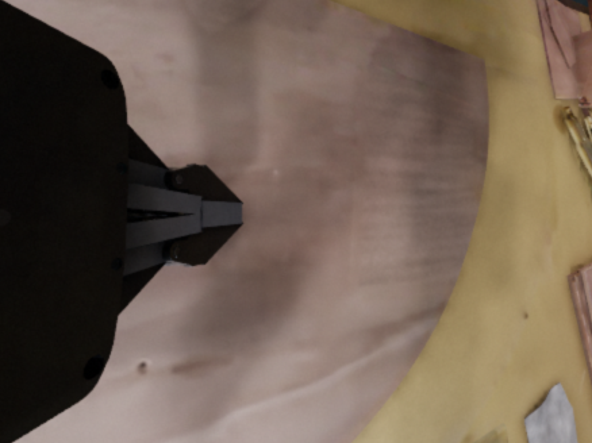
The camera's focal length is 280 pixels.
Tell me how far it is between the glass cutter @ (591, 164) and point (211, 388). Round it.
approx. 48 centimeters
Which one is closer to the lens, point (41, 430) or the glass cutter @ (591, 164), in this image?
point (41, 430)
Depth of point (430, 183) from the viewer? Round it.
approx. 23 centimeters
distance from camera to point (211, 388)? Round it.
approx. 19 centimeters
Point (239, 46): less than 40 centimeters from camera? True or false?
true
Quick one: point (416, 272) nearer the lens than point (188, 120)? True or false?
false
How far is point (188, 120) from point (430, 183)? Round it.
approx. 20 centimeters
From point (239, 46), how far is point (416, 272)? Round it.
approx. 22 centimeters
